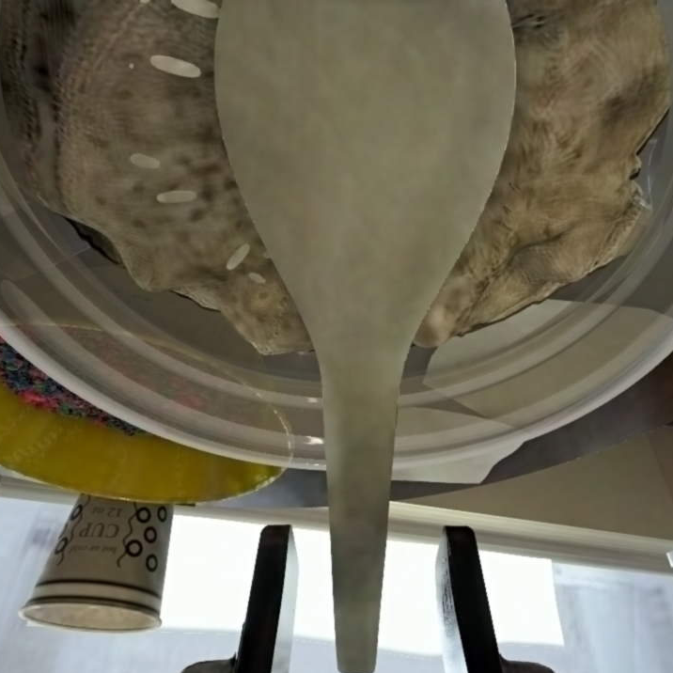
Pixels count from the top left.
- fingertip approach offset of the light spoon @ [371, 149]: 1 centimeter
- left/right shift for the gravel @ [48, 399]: left by 18 centimeters
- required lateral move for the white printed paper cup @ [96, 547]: left
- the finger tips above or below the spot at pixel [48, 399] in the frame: below
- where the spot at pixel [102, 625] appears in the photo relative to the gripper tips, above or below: below
